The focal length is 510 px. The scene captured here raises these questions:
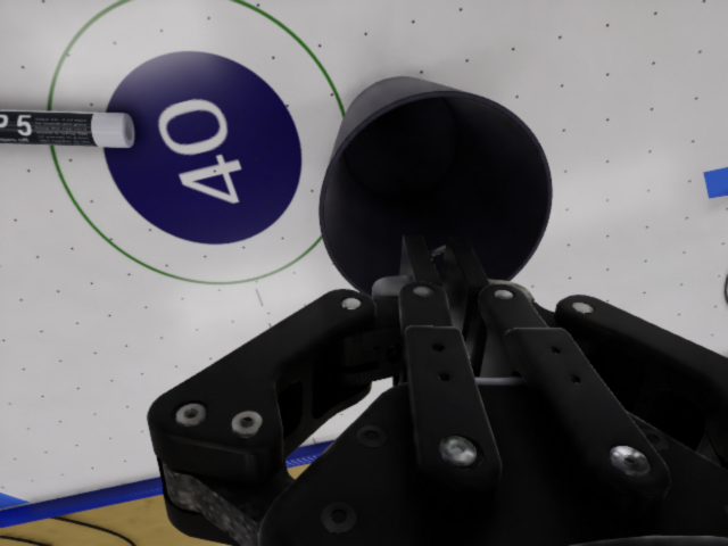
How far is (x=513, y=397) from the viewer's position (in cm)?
9.9

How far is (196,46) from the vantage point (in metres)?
0.267

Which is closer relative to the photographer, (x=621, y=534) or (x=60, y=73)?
(x=621, y=534)

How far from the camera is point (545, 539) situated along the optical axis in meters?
0.072

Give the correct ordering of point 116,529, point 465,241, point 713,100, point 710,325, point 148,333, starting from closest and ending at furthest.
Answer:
point 465,241, point 713,100, point 148,333, point 710,325, point 116,529

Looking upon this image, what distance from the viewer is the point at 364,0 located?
0.262 m

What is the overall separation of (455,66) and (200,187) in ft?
0.529

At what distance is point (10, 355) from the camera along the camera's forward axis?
0.350 metres

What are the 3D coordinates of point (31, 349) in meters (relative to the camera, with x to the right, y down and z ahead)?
(-0.228, 0.053, 0.349)

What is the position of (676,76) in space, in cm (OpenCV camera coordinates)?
(17.6, -11.1, 28.8)

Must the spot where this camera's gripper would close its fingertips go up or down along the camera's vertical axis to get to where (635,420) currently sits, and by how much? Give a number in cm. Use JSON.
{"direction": "down", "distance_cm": 3.1}

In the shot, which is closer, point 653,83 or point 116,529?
point 653,83

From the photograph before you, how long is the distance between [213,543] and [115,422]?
0.943ft

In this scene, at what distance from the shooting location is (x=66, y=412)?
37.6 centimetres

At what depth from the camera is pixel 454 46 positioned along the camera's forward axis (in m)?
0.274

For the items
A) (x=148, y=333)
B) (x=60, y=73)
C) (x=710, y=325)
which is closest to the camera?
(x=60, y=73)

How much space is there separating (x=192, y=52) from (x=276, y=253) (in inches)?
4.83

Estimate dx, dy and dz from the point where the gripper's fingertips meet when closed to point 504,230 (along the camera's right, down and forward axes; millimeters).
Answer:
(38, -15, 49)

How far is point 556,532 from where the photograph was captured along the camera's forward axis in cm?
7.3

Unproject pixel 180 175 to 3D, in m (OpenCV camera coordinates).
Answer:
(-0.108, -0.057, 0.299)

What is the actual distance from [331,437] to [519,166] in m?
0.273

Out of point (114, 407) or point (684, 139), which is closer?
point (684, 139)

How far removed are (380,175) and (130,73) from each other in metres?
0.146

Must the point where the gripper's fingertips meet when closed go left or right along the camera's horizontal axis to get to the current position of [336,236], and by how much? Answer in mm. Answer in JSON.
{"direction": "left", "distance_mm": 35}

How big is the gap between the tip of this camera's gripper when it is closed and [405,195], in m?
0.139

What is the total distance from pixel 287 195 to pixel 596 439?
253 mm

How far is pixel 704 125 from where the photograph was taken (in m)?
0.302
